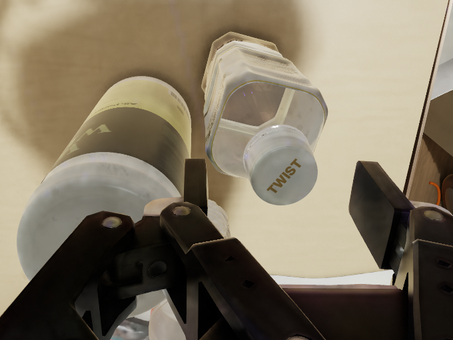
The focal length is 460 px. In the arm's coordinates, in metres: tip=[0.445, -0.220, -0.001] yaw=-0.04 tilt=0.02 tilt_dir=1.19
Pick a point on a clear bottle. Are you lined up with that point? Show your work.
Clear bottle: pixel (238, 68)
Spot straight below the gripper: (266, 154)
Error right in the picture ≈ -0.007 m
Error up in the picture ≈ 0.021 m
Picture right, in the arm's axes = (cos(yaw), sin(yaw)) = (cos(-0.04), sin(-0.04)) = (0.999, -0.040)
Picture up, in the arm's axes = (-sin(yaw), cos(yaw)) = (0.040, 0.999)
Move = error right · picture right + error up · picture up = -0.007 · (0.999, -0.040) + 0.021 · (0.040, 0.999) = (-0.006, 0.021) m
Target = tip + move = (0.445, -0.220) + (-0.006, 0.021) = (0.439, -0.199) m
Distance to move = √((-0.006)² + 0.021²) = 0.022 m
Lined up (within 0.02 m)? 0.022 ≥ 0.02, so no
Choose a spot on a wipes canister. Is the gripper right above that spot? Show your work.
Wipes canister: pixel (154, 120)
Spot straight below the gripper: (266, 154)
Error right in the picture ≈ -0.055 m
Error up in the picture ≈ -0.018 m, ignoring height (the point only appears above the landing spot because of the viewpoint)
Picture right, in the arm's axes = (cos(yaw), sin(yaw)) = (cos(-0.04), sin(-0.04)) = (0.999, -0.040)
Picture up, in the arm's axes = (-sin(yaw), cos(yaw)) = (0.040, 0.999)
Move = error right · picture right + error up · picture up = -0.055 · (0.999, -0.040) + (-0.018) · (0.040, 0.999) = (-0.056, -0.016) m
Target = tip + move = (0.445, -0.220) + (-0.056, -0.016) = (0.389, -0.236) m
Distance to move = √((-0.056)² + (-0.016)²) = 0.058 m
Lined up (within 0.02 m)? 0.058 ≥ 0.02, so no
